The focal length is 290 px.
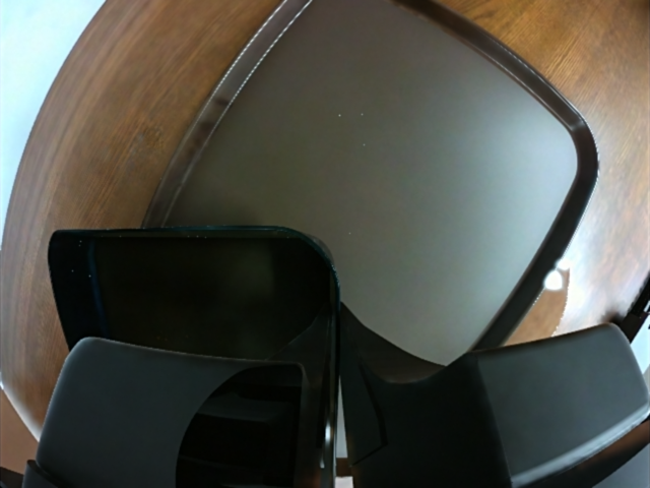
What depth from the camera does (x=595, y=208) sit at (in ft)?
0.577

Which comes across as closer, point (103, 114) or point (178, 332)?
point (178, 332)

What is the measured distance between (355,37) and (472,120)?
11.0 centimetres

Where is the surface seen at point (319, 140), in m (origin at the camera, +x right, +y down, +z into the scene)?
(-0.004, -0.074, 0.198)

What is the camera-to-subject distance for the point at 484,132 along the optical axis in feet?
0.596

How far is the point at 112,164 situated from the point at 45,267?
0.208m

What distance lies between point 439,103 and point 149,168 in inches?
9.77

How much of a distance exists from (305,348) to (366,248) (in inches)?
5.55

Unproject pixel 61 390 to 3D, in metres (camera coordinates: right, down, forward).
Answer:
(-0.019, 0.011, 0.012)

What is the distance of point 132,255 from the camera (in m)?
0.152

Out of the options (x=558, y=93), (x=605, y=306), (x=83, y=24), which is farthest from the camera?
(x=83, y=24)

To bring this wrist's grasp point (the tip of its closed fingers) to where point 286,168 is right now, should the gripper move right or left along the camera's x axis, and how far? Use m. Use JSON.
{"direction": "left", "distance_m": 0.031}

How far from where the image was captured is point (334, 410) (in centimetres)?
10.7

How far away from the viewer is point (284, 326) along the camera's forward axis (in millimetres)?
144

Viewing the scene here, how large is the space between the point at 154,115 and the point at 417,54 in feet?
0.761

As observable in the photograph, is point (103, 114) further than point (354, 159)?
Yes

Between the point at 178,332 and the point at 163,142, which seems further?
the point at 163,142

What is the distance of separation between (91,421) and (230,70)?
0.232m

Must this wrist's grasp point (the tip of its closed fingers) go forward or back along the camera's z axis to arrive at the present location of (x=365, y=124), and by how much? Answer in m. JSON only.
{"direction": "forward", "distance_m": 0.063}

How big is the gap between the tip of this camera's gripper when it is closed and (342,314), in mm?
27

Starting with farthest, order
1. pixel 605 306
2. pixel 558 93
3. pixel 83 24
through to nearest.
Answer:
pixel 83 24 > pixel 605 306 > pixel 558 93

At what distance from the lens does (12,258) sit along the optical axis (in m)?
0.279

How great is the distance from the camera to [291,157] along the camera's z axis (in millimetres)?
202

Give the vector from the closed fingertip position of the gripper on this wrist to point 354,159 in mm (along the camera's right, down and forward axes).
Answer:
(17, -89, 67)

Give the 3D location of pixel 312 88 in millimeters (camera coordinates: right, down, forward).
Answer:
(-9, -116, 194)

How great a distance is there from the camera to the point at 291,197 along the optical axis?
0.675 ft

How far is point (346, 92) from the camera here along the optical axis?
19.1 cm
